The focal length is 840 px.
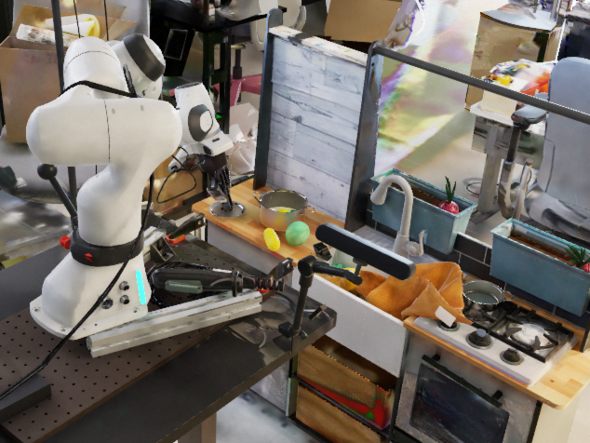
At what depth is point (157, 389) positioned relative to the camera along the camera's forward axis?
1483 millimetres

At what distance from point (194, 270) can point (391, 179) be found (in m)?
0.639

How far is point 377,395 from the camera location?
2080 millimetres

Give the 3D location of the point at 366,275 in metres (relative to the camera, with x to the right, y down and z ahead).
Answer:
(0.177, 0.135, 2.097)

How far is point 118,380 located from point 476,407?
84.1cm

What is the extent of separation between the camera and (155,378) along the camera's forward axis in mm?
1507

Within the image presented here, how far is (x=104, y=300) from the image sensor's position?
1.480 meters

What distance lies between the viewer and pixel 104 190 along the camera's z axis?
1.447m

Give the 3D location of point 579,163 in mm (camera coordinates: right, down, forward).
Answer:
(822, -168, 2443)

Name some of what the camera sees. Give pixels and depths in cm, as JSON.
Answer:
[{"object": "steel lid", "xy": [239, 208], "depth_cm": 231.1}, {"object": "metal pot", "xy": [276, 223], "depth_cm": 221.5}, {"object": "grey faucet spout", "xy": [405, 221], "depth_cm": 208.9}]

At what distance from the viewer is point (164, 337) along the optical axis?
1.582 meters

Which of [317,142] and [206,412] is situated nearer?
[206,412]

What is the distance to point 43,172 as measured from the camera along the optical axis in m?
1.857

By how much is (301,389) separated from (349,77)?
0.846 m

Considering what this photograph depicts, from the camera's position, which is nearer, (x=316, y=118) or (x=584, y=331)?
(x=584, y=331)

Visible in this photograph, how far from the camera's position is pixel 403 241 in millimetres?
2112

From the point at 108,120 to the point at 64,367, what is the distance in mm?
452

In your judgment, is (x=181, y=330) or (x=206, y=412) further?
(x=181, y=330)
